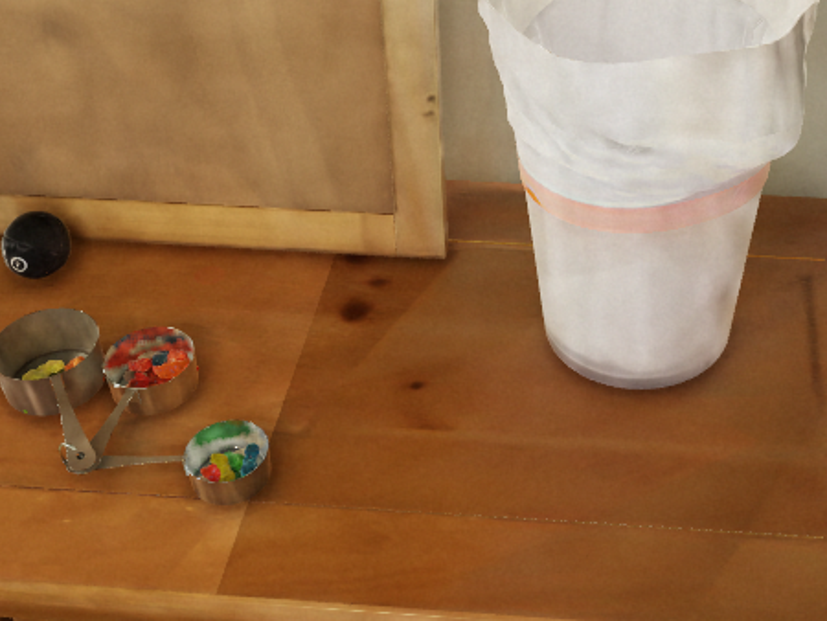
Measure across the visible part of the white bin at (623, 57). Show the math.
Actual span ≈ 21.3 cm
Edge pixels: (518, 163), (804, 103)
Span in the image = √((804 - 518)² + (163 - 103)²) = 292 px
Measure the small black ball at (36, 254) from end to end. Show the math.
Actual span ≈ 5.9 cm
Edge pixels: (36, 211), (36, 278)
Span in the image = 278 - 211 = 67 px
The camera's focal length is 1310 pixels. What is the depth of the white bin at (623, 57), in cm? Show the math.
Distance = focal length × actual span / span in the image = 1310 × 21.3 / 292 = 95.6 cm
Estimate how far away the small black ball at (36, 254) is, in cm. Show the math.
Distance = focal length × actual span / span in the image = 1310 × 5.9 / 67 = 115.4 cm
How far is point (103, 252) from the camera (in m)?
1.190
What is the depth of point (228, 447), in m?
0.994
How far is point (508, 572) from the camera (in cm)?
90.4
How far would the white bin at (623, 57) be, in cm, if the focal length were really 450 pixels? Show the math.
Distance = focal length × actual span / span in the image = 450 × 21.3 / 292 = 32.8 cm
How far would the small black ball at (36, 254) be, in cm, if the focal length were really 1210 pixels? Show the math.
Distance = focal length × actual span / span in the image = 1210 × 5.9 / 67 = 106.6 cm
